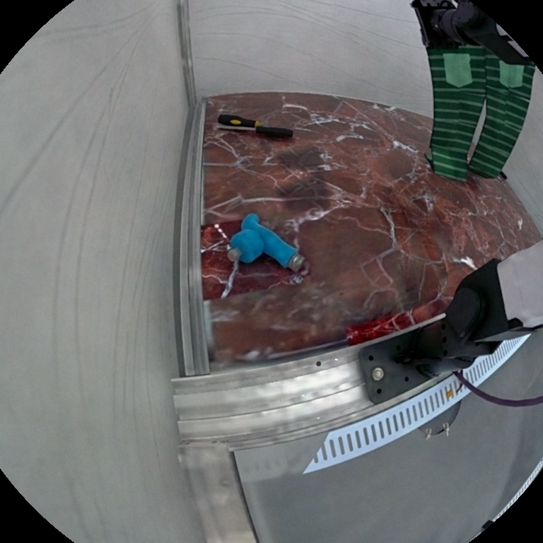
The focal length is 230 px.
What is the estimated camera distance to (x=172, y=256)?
33.4cm

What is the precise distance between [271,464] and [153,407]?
129 millimetres

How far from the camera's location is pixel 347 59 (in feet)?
1.624

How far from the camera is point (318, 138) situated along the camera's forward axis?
0.432 metres

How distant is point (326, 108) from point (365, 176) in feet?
1.015

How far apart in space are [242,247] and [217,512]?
11.97 inches

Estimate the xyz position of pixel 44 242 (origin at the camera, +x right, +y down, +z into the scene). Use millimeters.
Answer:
(-113, -14, 74)

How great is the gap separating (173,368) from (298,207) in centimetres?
27.9

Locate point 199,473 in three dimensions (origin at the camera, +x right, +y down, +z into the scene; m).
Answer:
(-0.073, 0.205, 0.163)

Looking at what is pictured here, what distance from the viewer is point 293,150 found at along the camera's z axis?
402 millimetres

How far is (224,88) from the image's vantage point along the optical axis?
0.553m

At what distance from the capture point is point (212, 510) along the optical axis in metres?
0.143

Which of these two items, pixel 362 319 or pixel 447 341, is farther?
pixel 362 319

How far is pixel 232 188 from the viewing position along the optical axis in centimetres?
34.4

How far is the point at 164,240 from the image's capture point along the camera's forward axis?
29.9cm

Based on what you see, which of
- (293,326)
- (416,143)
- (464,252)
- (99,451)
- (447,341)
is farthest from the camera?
(416,143)

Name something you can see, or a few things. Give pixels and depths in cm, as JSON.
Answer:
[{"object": "black screwdriver", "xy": [273, 131], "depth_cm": 40.8}, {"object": "striped trousers", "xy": [452, 97], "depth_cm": 29.9}]

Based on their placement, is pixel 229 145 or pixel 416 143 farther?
pixel 416 143
